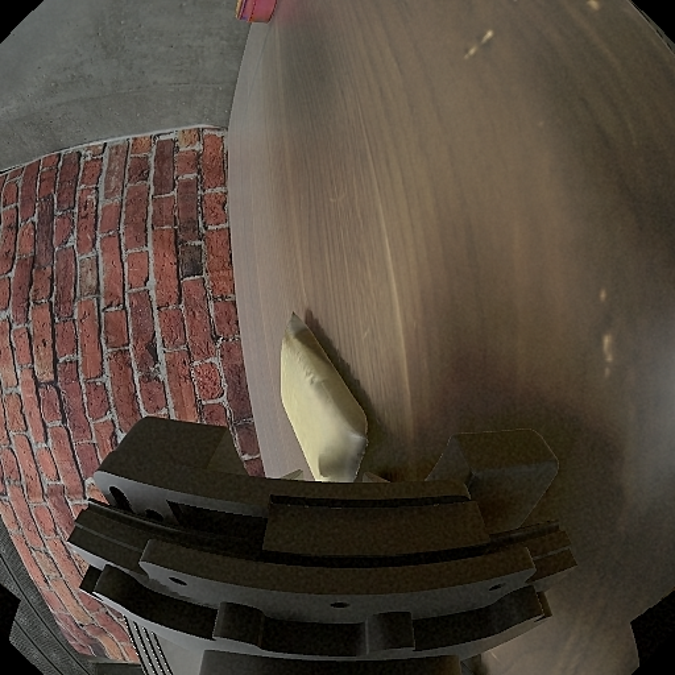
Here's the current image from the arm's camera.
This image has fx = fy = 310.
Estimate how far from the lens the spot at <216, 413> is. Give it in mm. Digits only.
666
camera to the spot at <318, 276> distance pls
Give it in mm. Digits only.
182
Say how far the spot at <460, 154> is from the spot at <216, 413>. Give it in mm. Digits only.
710
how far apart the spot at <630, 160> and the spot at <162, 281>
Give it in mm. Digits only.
761
